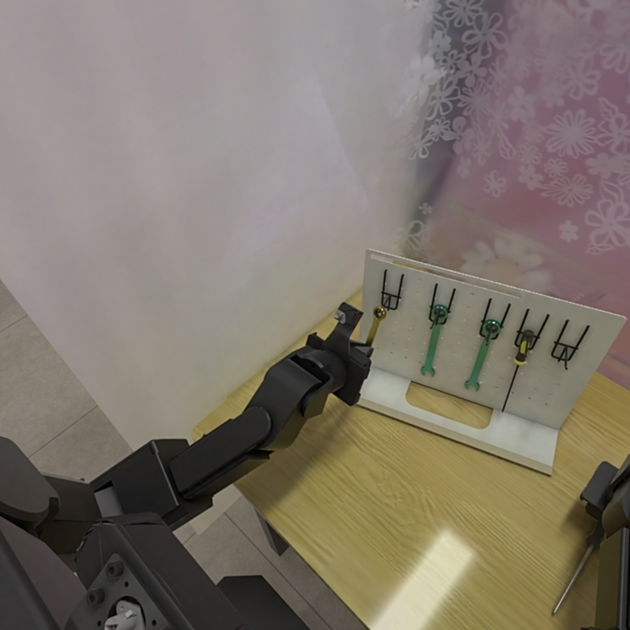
(1) Q: distance between the green wrench at (480, 360) and the white pegboard at (532, 432), in cm? Format: JSON
Solution: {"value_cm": 16.3}
(2) Is it the green wrench at (480, 360) or the point at (161, 494) that's closer to the camera? Format: JSON
Solution: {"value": "point at (161, 494)"}
(3) Work out how far the point at (437, 289) is from the point at (514, 309). Use cm. Format: JSON
Solution: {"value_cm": 11.0}
(4) How much distance separates the camera from the point at (391, 426), in cm? Format: JSON
Solution: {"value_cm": 85.2}
(5) Say the depth of the point at (379, 569). Use cm. Format: JSON
Solution: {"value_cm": 71.3}
(6) Guess how far the point at (437, 289) is from the lens. Use cm. Format: JSON
Solution: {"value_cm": 74.0}
(7) Camera distance of the white pegboard at (532, 432), in cm? Format: JSON
Solution: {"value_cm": 83.1}
